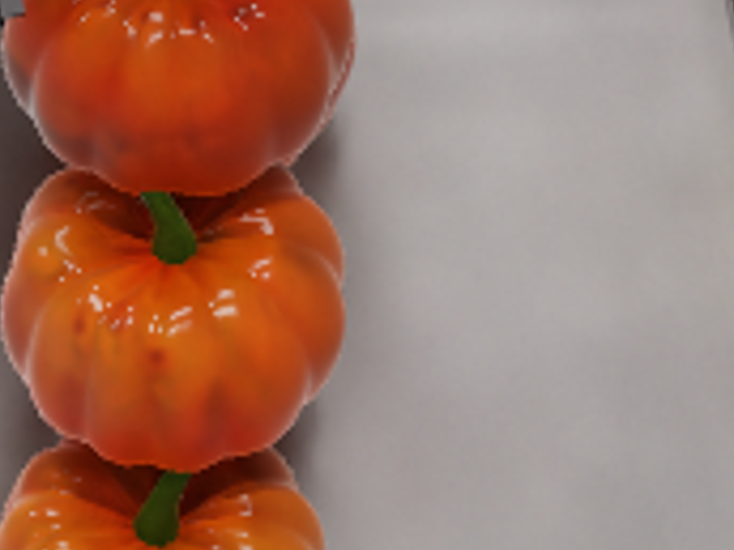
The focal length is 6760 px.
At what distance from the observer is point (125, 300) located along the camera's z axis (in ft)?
5.451

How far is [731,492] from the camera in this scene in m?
1.781

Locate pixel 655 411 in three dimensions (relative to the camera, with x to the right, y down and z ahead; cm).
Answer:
(7.6, 3.6, 179.5)

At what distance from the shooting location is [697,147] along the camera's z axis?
1845 mm

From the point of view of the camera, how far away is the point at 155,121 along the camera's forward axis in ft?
5.386

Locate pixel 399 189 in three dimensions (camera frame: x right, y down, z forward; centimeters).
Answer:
(0.9, -2.3, 183.4)

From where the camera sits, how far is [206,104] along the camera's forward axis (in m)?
1.639

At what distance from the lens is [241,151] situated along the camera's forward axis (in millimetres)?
1650

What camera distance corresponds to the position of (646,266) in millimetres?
1822

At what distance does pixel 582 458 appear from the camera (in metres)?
1.785

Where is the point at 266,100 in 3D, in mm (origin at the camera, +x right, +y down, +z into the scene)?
(-24, -43, 1646)

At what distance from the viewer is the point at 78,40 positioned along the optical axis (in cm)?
164.0

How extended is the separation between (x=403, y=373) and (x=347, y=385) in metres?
0.015
